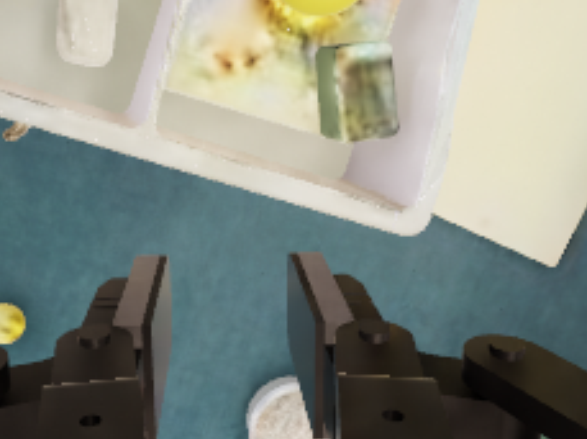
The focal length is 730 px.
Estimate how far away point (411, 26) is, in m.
0.24
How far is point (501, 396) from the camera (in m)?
0.10
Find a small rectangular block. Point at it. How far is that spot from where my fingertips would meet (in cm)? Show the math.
Where the fingertips would meet: at (229, 308), depth ≈ 15.2 cm
Small rectangular block: at (342, 70), depth ≈ 21.6 cm
Ahead = object depth - fingertip depth = 21.6 - 15.2 = 6.4 cm
Right of the fingertips ≈ 3.5 cm
Down from the fingertips ≈ -5.9 cm
Total distance = √(ahead² + right² + down²) = √(6.4² + 3.5² + (-5.9)²) = 9.4 cm
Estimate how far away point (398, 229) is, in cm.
20.6
